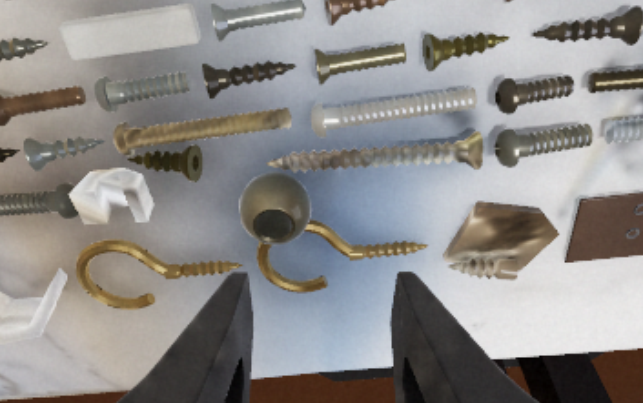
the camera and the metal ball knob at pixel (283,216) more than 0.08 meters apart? Yes.
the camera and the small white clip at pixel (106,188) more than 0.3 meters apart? No.
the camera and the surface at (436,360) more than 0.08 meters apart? No.
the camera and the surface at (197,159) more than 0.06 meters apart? Yes.
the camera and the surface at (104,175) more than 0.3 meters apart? No.
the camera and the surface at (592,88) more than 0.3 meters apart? No.
